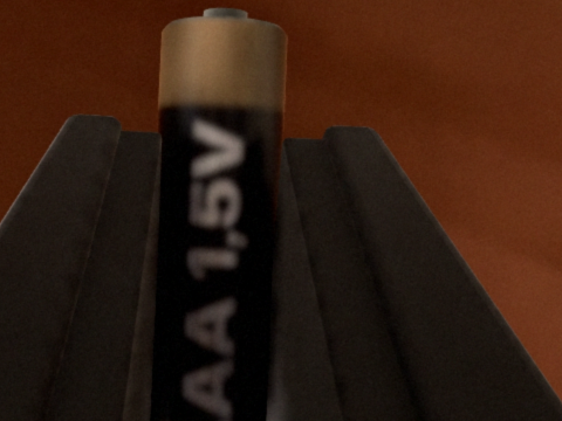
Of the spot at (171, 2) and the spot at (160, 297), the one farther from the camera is the spot at (171, 2).
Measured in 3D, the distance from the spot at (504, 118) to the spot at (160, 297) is 10.9 centimetres.
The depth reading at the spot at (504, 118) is 16.7 centimetres.
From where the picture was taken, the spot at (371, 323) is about 4.6 centimetres away.
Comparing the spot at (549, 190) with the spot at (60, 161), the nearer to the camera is the spot at (60, 161).
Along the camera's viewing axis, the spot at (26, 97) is 15.1 centimetres out.
